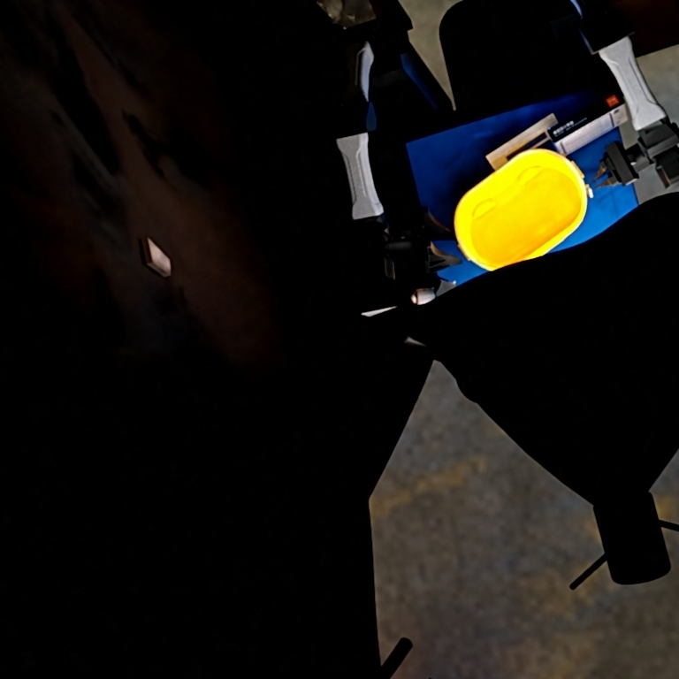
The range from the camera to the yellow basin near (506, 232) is 9.1 ft.
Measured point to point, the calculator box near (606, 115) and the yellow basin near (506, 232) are 1.2 ft apart.
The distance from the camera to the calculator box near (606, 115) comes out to 8.6 ft.
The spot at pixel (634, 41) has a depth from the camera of 11.0 ft.
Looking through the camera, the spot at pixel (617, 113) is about 8.7 ft away.
